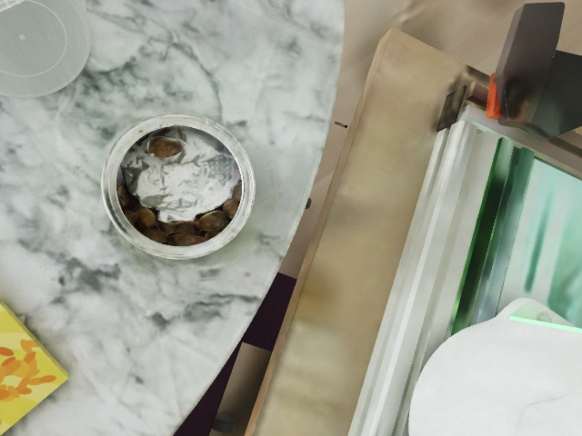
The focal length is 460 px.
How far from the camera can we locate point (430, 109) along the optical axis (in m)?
0.407

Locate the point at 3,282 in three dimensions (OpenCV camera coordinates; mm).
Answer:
(-178, 40, 284)

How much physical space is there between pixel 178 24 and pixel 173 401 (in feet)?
0.856

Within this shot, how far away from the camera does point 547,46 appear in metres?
0.373

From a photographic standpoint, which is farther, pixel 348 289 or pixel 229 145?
pixel 348 289

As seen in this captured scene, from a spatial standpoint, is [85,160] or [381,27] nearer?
[85,160]

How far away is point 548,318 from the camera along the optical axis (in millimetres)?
346

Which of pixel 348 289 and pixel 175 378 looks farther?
pixel 348 289

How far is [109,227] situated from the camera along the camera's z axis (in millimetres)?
302

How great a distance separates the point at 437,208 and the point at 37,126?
290 mm

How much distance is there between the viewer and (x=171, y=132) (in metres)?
0.273

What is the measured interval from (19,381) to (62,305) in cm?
4.9

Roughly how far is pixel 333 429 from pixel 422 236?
0.164 m

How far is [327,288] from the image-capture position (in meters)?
0.364

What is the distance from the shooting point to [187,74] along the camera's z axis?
327mm

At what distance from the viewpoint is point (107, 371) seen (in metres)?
0.292

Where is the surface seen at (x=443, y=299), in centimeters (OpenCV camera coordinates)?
(11.5, 6.2, 34.6)

